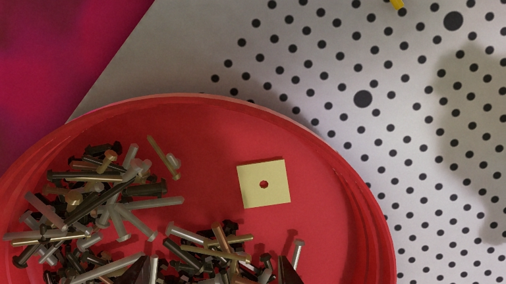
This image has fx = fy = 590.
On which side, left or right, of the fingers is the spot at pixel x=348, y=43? right
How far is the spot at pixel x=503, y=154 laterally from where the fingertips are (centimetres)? right: 10
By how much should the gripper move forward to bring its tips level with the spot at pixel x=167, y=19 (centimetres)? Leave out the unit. 3
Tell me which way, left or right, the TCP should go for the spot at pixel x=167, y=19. left
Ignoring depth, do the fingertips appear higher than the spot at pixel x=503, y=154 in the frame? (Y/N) N.
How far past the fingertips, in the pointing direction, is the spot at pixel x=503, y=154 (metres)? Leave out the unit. 0.03
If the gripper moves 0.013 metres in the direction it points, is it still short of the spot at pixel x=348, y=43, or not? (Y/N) Y.
